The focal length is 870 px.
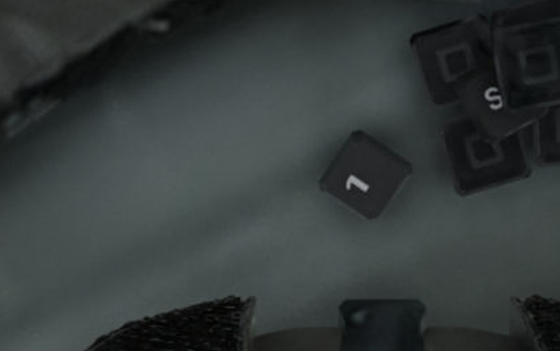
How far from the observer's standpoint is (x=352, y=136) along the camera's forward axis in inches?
7.62

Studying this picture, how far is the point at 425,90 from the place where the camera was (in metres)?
0.187

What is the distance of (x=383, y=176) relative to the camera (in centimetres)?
19.1

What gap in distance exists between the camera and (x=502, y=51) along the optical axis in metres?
0.178

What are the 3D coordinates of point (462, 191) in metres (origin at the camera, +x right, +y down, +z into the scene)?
(0.040, 0.004, 0.189)

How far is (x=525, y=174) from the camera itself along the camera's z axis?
188 millimetres

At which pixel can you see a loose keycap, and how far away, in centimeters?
[392, 350], 16.8 centimeters

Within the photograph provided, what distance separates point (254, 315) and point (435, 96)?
2.53 inches

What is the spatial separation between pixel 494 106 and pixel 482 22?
1.9cm

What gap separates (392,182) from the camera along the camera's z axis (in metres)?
0.191

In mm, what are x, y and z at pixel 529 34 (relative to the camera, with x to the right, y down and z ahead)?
(52, -29, 176)

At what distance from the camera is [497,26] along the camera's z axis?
0.184 meters

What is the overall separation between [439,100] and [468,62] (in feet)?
0.034

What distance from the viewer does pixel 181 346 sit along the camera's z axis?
0.451 ft

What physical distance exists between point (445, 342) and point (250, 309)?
0.115 ft
